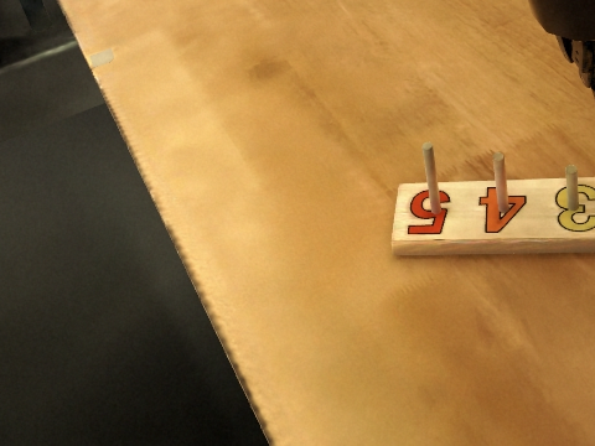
So how far is the spot at (512, 196) from the spot at (279, 402), in centimetres? Answer: 19.5 cm
So how far is the spot at (258, 258) from the spot at (511, 236), in centimetres? Answer: 15.9 cm
So how far is the spot at (370, 119) from the spot at (249, 124), in centimetres? Answer: 9.3 cm
